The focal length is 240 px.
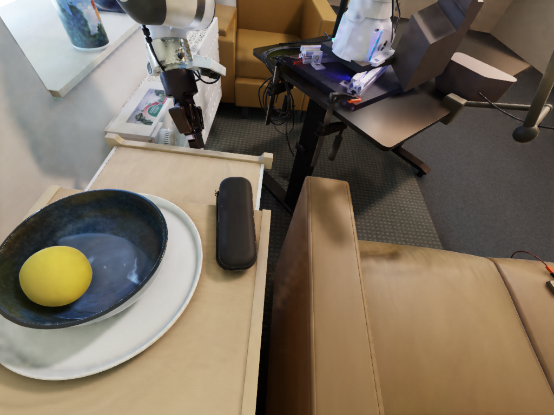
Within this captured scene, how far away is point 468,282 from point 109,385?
906 mm

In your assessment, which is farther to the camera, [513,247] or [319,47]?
[513,247]

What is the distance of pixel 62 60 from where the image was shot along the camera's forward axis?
59.0 centimetres

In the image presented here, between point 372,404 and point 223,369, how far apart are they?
21.5 centimetres

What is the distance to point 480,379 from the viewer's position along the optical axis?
60.5 cm

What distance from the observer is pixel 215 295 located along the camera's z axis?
0.357m

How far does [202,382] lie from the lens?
0.295m

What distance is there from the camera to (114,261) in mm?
348

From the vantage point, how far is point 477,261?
814 mm

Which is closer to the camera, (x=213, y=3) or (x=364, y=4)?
(x=213, y=3)

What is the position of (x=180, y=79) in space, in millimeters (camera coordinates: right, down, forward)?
(-209, -277, 526)

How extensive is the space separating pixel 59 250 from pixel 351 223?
0.477 metres

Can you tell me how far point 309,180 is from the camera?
0.572 m

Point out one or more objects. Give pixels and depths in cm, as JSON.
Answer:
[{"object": "black eyeglass case", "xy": [235, 257], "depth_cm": 35.9}, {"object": "spray bottle", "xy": [81, 18], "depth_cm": 57.6}, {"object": "yellow lemon", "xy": [64, 269], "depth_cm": 28.0}]

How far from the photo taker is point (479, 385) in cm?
59.9

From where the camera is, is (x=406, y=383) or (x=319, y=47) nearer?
(x=406, y=383)

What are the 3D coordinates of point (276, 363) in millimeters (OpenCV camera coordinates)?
(-2, 450, 696)

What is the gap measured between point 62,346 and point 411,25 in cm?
102.8
